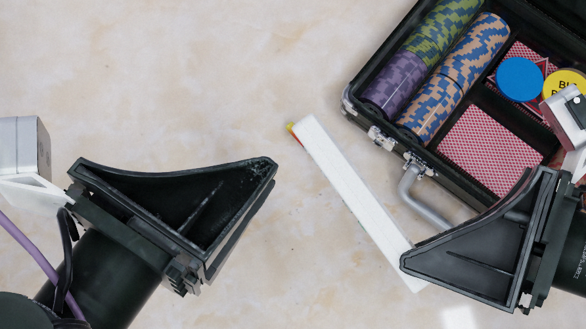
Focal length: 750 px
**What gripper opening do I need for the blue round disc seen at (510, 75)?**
4.9 cm

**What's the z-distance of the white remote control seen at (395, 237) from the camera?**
52.9 cm

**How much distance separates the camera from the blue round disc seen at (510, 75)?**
76.3 cm

